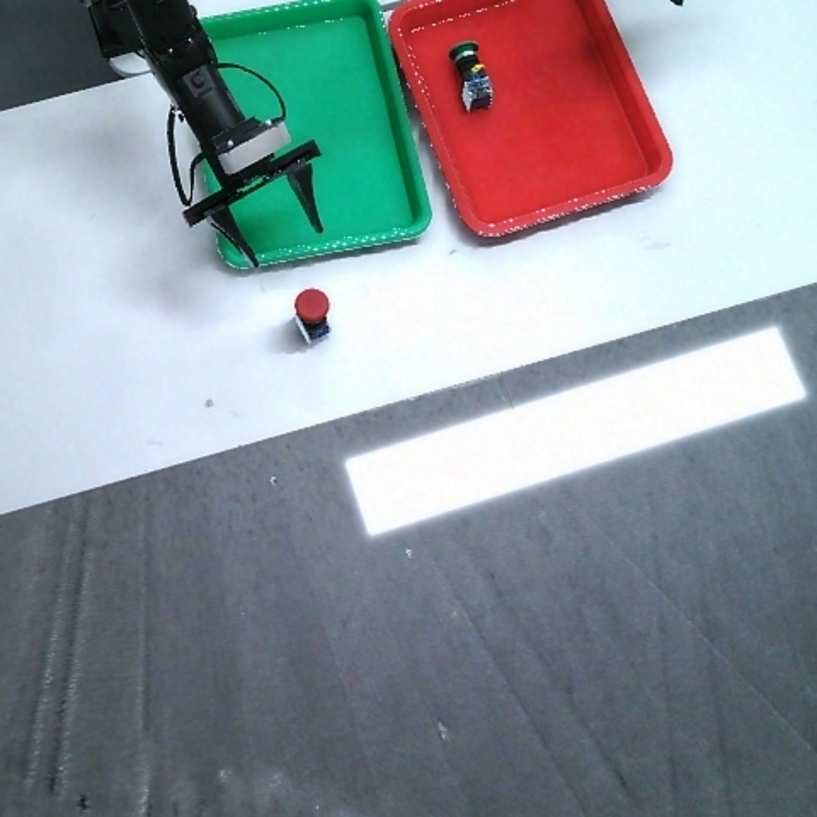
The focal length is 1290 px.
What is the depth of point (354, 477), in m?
1.319
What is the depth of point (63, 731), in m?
1.253
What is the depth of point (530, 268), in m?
1.482
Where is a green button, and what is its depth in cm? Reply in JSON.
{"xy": [468, 55], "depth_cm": 151.5}
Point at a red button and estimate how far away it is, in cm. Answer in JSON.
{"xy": [314, 312], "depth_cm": 138.6}
